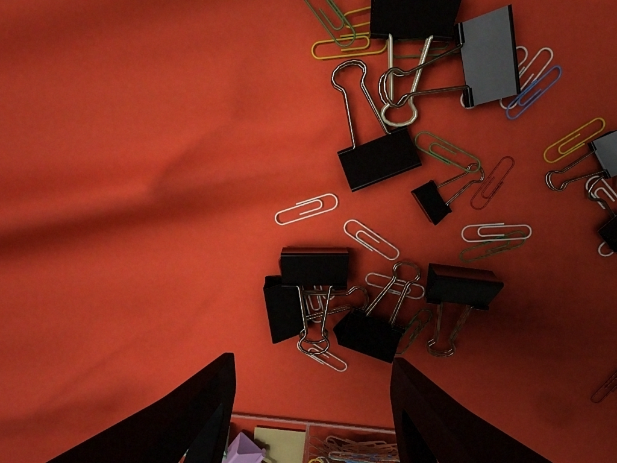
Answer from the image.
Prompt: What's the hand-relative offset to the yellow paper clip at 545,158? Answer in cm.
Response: Right by 10 centimeters, up by 6 centimeters, forward by 7 centimeters

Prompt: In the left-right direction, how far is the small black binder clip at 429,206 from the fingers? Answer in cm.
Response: Right by 5 centimeters

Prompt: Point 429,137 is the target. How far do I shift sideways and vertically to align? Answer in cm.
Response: Right by 5 centimeters, up by 7 centimeters

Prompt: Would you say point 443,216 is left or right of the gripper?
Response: Right

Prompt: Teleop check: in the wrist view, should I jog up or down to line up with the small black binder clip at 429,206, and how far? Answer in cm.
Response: Up by 4 centimeters

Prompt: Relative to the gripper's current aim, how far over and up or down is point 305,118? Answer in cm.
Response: Left by 0 centimeters, up by 7 centimeters

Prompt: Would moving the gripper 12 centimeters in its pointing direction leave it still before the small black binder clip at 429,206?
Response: No

